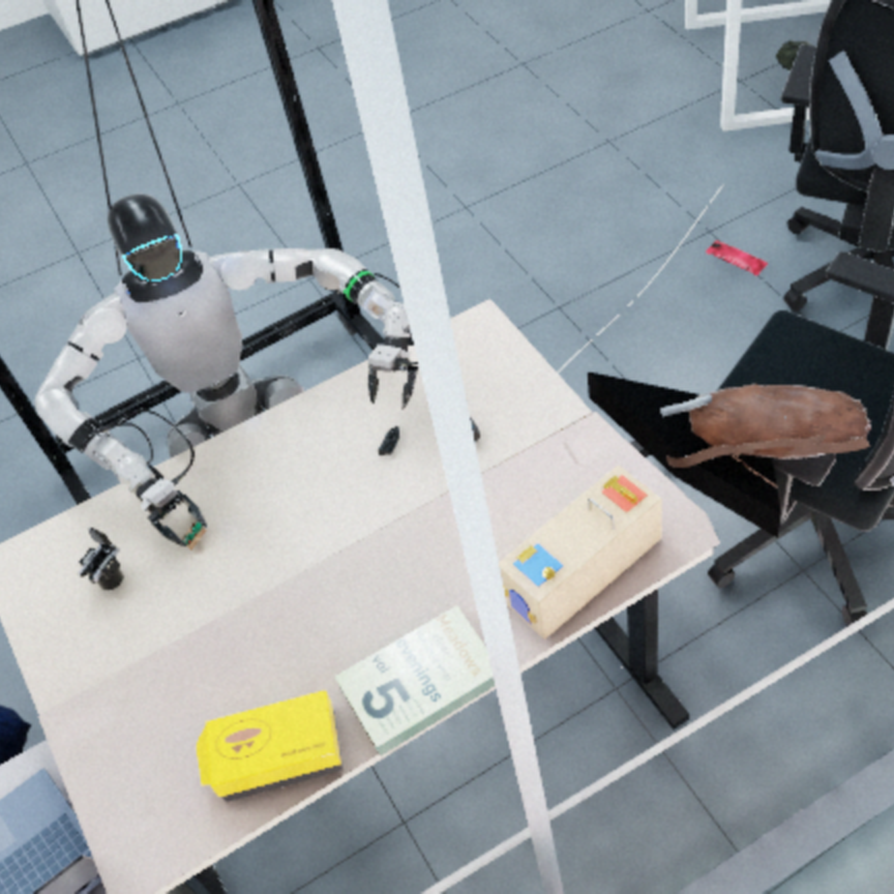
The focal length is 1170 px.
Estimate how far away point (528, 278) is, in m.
3.828
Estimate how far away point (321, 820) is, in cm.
274.8
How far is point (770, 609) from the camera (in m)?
3.028
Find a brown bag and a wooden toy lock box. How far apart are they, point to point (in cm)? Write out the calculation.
Brown bag: pixel (826, 448), depth ≈ 227.6 cm
Wooden toy lock box: pixel (603, 541), depth ≈ 207.3 cm
Difference in the image plane ≈ 47.0 cm
Depth difference = 227.6 - 207.3 = 20.3 cm
Total distance = sqrt(difference in the image plane^2 + depth difference^2) = sqrt(47.0^2 + 20.3^2) = 51.2 cm
